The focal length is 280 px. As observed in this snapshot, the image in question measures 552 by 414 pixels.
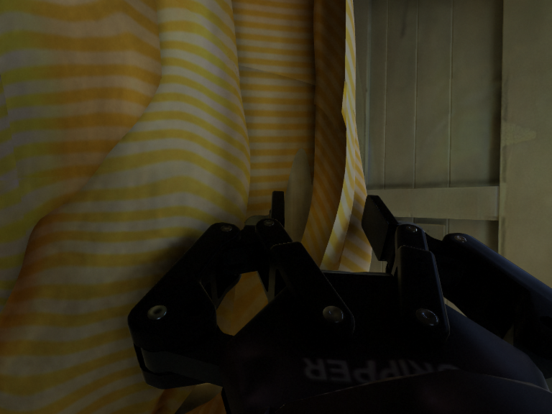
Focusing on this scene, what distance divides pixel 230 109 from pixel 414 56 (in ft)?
2.73

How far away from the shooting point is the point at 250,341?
7.5cm

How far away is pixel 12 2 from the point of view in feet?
0.31

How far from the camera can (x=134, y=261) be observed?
0.11 metres

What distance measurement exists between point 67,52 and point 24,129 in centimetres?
3.3

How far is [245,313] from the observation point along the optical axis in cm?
20.3

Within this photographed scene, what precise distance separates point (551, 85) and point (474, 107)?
136 millimetres

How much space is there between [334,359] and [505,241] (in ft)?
2.41

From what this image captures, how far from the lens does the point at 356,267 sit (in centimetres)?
17.4

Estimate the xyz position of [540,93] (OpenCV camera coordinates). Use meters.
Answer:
(0.549, -0.235, 0.586)

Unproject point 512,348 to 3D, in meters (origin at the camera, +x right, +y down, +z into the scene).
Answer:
(0.064, 0.039, 0.077)

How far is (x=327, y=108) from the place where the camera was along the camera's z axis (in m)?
0.19

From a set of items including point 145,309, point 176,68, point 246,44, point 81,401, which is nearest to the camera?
point 145,309

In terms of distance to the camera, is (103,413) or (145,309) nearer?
(145,309)

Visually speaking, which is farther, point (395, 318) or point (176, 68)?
point (176, 68)

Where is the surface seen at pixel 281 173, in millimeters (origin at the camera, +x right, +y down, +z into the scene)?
(4, -24, 201)

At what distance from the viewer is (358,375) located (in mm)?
68

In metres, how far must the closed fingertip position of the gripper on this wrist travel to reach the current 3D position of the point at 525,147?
0.67

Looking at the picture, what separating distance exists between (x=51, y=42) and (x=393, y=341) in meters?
0.15

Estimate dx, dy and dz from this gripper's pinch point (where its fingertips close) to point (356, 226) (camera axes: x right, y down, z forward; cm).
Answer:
(2.2, 1.3, 0.3)

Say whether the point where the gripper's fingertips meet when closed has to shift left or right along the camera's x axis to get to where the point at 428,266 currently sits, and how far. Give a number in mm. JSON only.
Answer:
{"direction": "right", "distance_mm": 23}

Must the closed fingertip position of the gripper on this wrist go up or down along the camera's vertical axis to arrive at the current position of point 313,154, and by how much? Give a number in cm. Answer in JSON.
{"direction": "up", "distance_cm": 3.7}

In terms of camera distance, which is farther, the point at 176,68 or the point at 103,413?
the point at 176,68

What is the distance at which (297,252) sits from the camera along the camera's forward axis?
100mm

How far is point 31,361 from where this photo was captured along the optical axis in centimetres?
10.0

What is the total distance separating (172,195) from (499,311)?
0.453ft

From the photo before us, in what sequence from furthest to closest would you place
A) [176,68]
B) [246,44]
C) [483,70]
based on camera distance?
1. [483,70]
2. [246,44]
3. [176,68]
